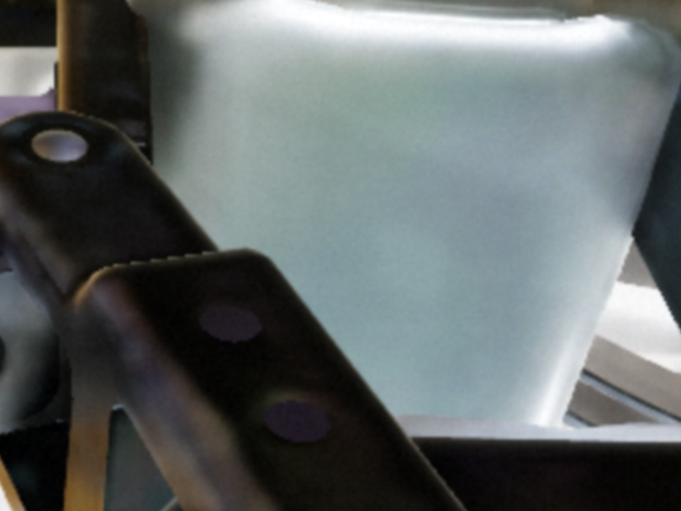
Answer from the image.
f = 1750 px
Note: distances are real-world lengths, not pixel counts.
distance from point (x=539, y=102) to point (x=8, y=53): 71.9 cm.
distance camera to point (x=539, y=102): 15.6 cm.
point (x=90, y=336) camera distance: 10.5 cm.
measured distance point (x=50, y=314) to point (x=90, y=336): 0.8 cm.
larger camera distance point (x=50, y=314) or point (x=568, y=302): Point (x=568, y=302).
